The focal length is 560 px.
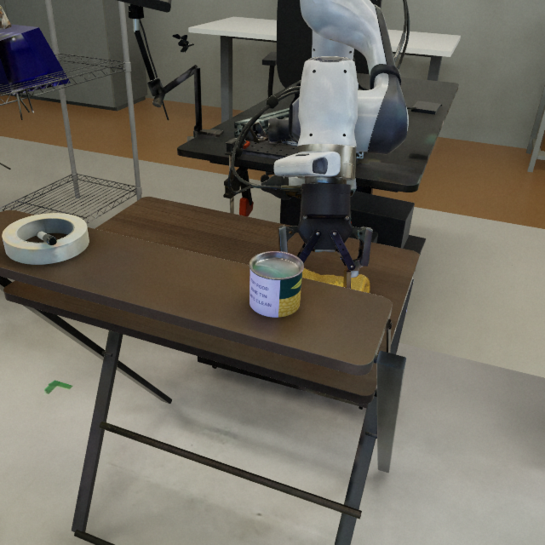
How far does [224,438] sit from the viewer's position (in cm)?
159.3

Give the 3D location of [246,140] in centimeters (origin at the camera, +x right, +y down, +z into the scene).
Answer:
(-6.7, -34.0, 143.2)

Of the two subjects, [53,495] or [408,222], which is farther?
[408,222]

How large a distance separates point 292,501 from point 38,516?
2.049 feet

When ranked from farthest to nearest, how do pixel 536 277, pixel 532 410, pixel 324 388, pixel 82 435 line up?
pixel 536 277 → pixel 532 410 → pixel 82 435 → pixel 324 388

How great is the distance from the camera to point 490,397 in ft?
5.829

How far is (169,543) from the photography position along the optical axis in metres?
1.311

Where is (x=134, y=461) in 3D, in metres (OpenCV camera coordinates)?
(-0.375, 0.513, 1.510)

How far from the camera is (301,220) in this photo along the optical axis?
2.752ft

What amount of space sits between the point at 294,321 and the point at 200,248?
457 millimetres

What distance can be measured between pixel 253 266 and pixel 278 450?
101.8 cm

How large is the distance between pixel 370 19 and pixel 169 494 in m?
1.187

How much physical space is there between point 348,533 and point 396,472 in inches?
17.65

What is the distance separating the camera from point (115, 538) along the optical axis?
1317mm

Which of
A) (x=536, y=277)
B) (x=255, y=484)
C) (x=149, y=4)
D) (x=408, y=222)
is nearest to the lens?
(x=149, y=4)

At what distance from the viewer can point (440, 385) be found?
1.817m

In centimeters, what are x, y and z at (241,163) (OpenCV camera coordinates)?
(-7.5, -26.1, 134.2)

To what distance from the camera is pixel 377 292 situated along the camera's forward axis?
3.193ft

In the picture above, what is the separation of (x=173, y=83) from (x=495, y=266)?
1715mm

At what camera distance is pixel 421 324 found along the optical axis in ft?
6.901

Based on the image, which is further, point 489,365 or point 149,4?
point 489,365

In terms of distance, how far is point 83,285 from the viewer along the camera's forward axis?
0.719m

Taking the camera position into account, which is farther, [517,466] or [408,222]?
[408,222]
